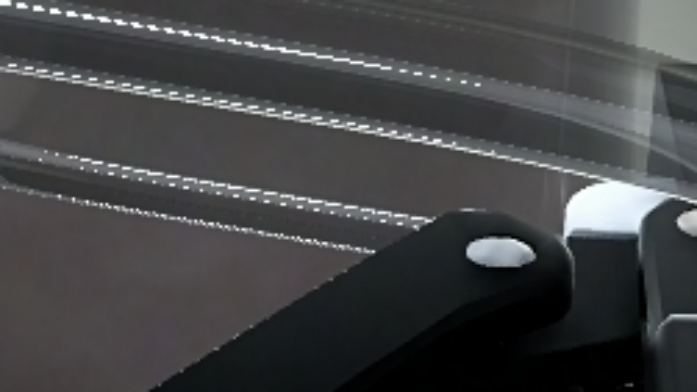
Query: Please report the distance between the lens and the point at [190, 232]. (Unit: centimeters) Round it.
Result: It's about 45 centimeters away.
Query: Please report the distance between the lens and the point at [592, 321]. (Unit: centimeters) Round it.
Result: It's about 12 centimeters away.
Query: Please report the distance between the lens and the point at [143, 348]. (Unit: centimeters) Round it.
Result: It's about 45 centimeters away.
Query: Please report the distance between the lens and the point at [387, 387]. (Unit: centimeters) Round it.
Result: It's about 11 centimeters away.
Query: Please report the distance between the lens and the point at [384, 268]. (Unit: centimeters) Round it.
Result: It's about 12 centimeters away.
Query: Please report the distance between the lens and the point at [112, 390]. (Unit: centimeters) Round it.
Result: It's about 44 centimeters away.
